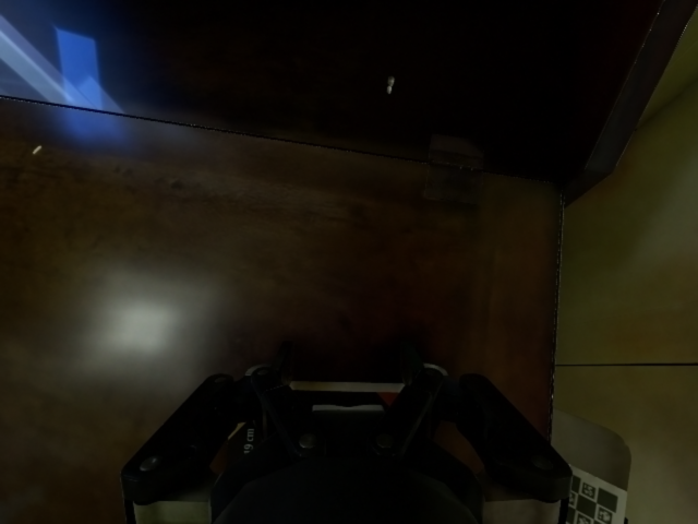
Q: What's the fingertip-to-target distance if the target is the spot at x=58, y=280? Report lengths in cm. A rough figure will do.
A: 23 centimeters
Q: up/down in my cam frame to face the spot at x=148, y=43
A: up
Q: Sideways and up-down adjustment to point the claw at the spot at x=26, y=30? Report lengths in cm. A rough figure will do.
A: left 32 centimeters, up 27 centimeters
Q: how far do the fingers have to go forward to get to the spot at x=148, y=43
Report lengths in cm. A rough figure will do.
A: 12 centimeters
Q: Forward gap along the gripper's axis between gripper tips and the spot at x=26, y=30? Report lengths in cm. A rough figure will do.
A: 14 centimeters
Q: Need the left-right offset of the spot at x=148, y=43 wrt the fingertips. Report lengths in cm. A rough figure will do.
A: left 19 centimeters
